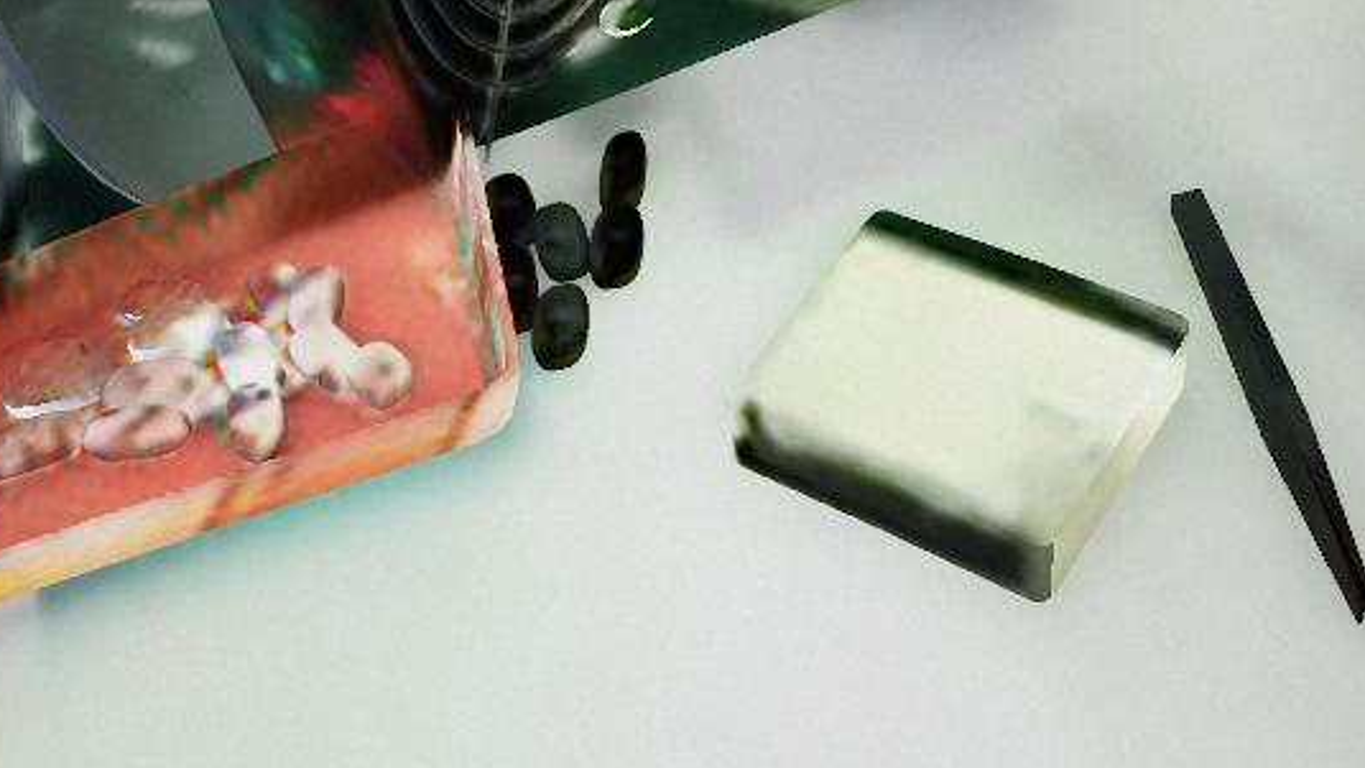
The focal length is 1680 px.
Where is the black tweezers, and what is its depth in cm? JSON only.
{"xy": [1197, 220], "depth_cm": 31.6}
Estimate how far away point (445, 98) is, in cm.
36.6
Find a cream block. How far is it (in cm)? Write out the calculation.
Position in the image: (853, 406)
Opposite edges: (793, 313), (1132, 470)
Size in pixels = √((1132 - 793)² + (470 - 313)²) = 374 px
Actual size ≈ 6.5 cm
Depth = focal length · actual size / size in pixels = 1680 · 6.5 / 374 = 29.2 cm
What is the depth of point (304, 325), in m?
0.344
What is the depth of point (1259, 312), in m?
0.298
